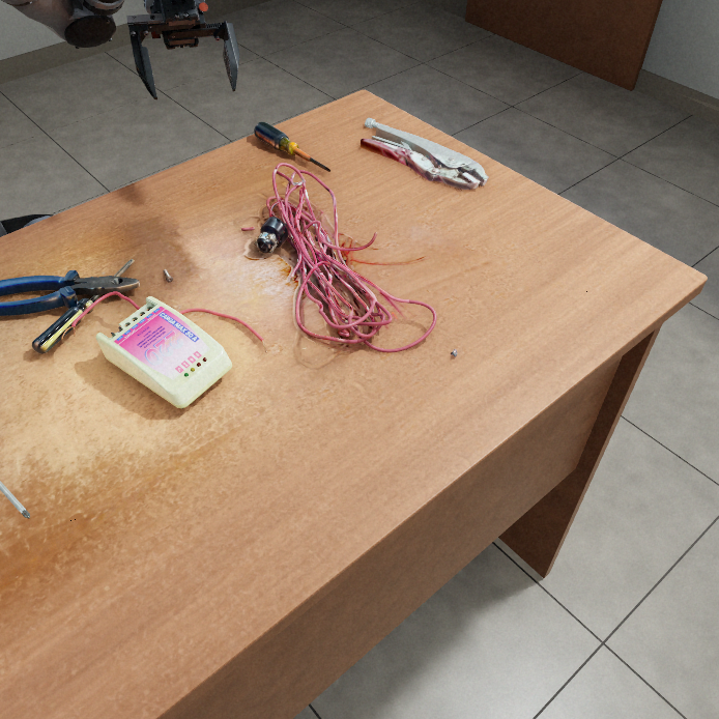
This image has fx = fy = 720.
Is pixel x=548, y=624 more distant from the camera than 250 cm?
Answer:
No
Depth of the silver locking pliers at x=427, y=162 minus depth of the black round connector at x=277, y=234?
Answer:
~13.7 cm
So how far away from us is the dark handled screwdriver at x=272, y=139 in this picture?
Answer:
~98.6 cm
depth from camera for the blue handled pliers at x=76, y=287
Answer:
~77.0 cm
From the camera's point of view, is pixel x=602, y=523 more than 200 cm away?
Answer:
No
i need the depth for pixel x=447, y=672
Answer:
~124.5 cm
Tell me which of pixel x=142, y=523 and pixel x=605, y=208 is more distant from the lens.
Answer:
Pixel x=605, y=208
